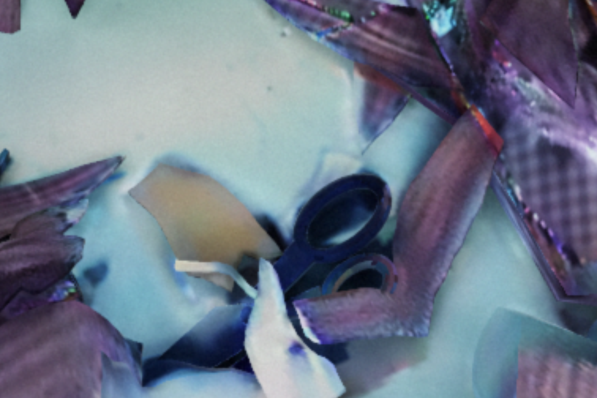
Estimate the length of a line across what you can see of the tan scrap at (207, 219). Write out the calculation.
Actual size ≈ 5.3 cm
Endpoints: (172, 250), (235, 197)
Size in pixels = sqrt((235 - 172)^2 + (250 - 197)^2) = 82 px
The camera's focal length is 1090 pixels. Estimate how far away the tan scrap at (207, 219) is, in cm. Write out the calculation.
Distance = focal length * actual size / size in pixels = 1090 * 5.3 / 82 = 70.5 cm
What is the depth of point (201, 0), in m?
0.726
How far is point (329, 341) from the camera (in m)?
0.645
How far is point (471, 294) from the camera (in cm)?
69.7
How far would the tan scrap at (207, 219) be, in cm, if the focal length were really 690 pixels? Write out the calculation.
Distance = focal length * actual size / size in pixels = 690 * 5.3 / 82 = 44.6 cm
